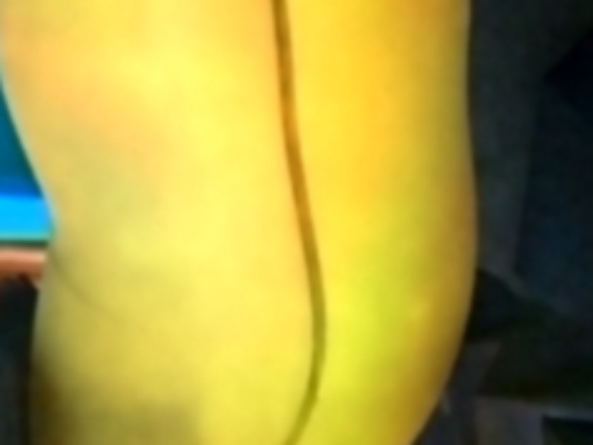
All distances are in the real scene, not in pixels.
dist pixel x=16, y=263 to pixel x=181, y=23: 10.5 centimetres
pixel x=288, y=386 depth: 9.6 centimetres
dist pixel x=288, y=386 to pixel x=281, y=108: 2.2 centimetres
